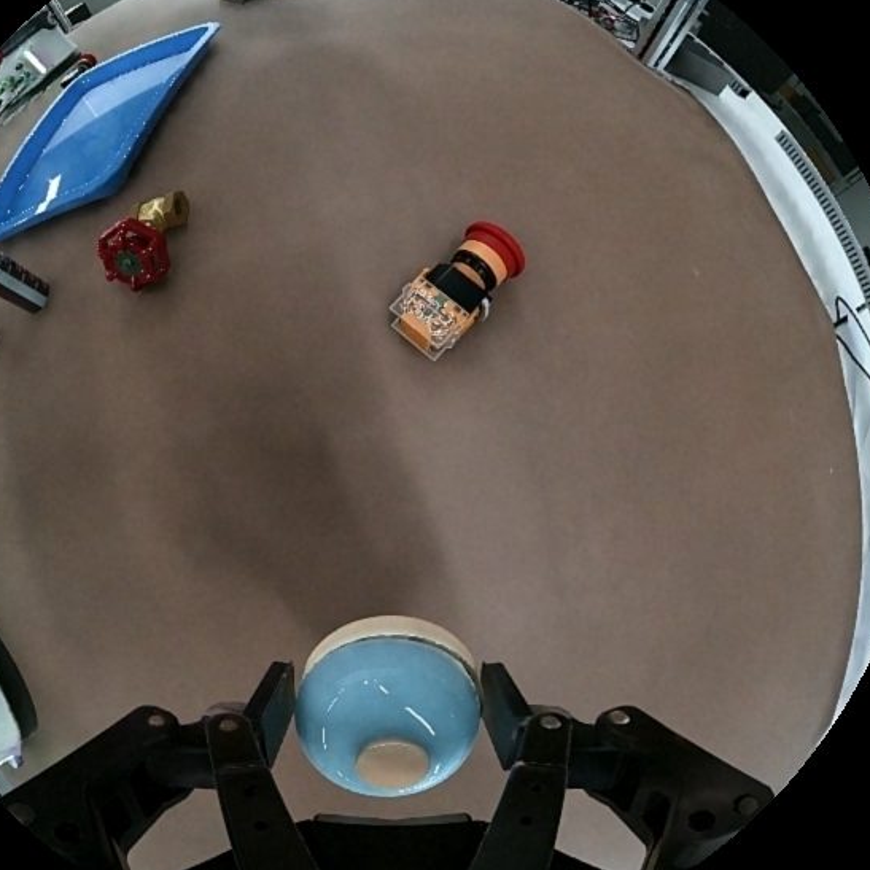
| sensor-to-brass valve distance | 0.184m |
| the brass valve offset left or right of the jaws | left by 0.159m |
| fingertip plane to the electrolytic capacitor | 0.043m |
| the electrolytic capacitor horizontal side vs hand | left |
